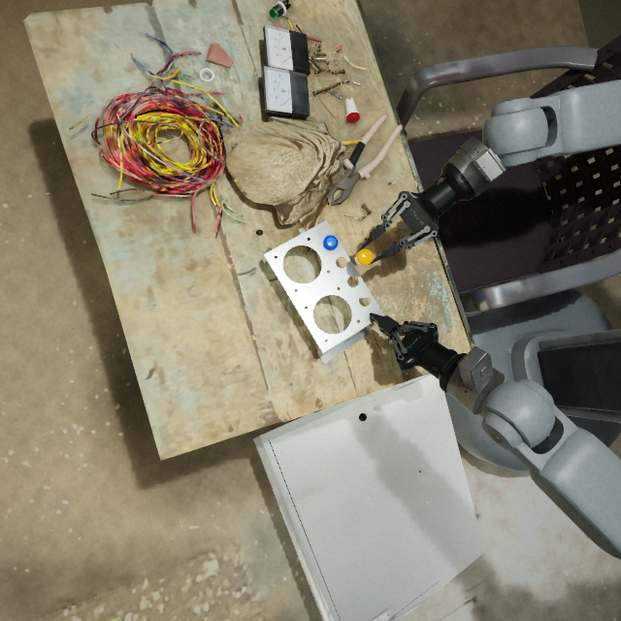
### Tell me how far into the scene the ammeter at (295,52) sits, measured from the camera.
1012 mm

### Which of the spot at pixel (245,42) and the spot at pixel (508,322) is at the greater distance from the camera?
the spot at pixel (508,322)

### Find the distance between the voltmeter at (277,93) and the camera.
985 mm

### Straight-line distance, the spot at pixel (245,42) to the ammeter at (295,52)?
114 mm

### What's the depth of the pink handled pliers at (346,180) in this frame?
1024 mm

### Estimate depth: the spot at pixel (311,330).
920 mm

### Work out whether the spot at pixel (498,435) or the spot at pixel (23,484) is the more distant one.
the spot at pixel (23,484)

